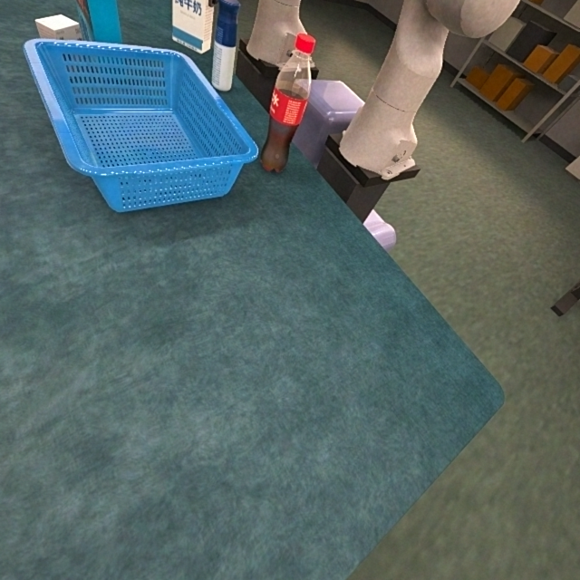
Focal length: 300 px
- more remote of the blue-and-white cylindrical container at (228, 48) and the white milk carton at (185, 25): the blue-and-white cylindrical container
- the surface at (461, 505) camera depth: 109.0 centimeters
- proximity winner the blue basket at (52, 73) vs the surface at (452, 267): the blue basket at (52, 73)
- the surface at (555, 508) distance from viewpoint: 118.5 centimeters
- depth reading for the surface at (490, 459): 122.2 centimeters
